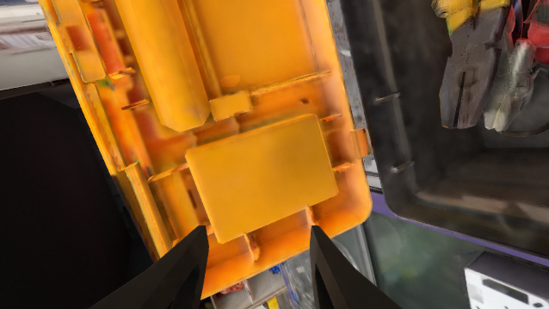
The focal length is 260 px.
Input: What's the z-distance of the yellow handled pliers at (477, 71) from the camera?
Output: 6.4 in
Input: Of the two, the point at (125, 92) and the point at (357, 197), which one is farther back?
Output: The point at (357, 197)
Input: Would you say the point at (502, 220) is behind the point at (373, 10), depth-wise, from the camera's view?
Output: No
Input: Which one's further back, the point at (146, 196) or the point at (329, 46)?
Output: The point at (329, 46)
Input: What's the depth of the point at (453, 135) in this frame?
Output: 8.5 in
